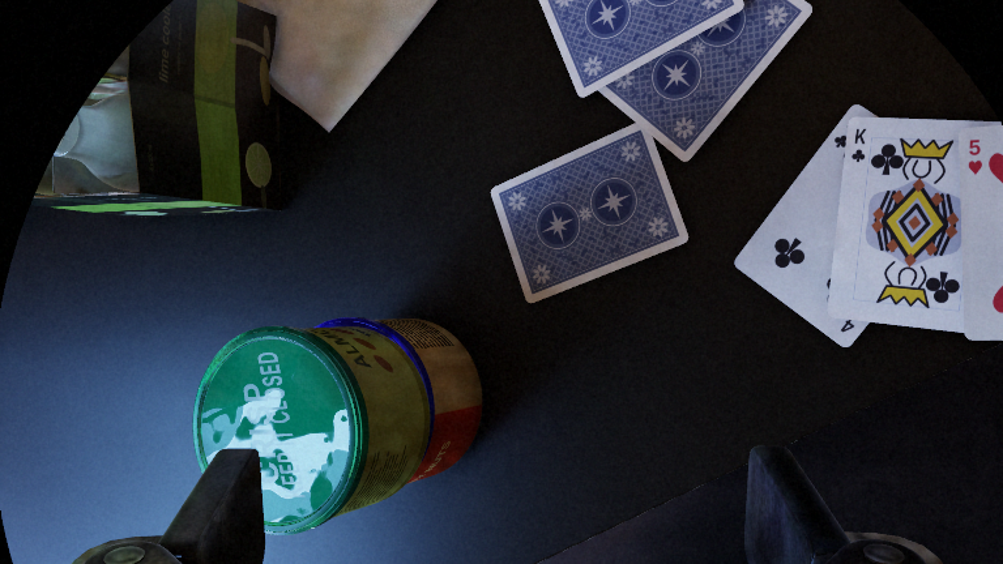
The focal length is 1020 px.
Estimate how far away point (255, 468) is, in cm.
17.5
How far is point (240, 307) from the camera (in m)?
0.592
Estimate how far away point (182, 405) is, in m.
0.610
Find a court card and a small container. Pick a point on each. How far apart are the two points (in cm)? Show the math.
Court card: at (899, 158), depth ≈ 43.8 cm
Small container: at (393, 438), depth ≈ 43.4 cm
Gap across the image ≈ 24.8 cm
Depth gap = 43.8 - 43.4 = 0.4 cm
Straight-line distance = √(gap across the image² + depth gap²) = √(24.8² + 0.4²) = 24.8 cm
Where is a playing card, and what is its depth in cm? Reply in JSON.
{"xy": [802, 222], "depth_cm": 45.6}
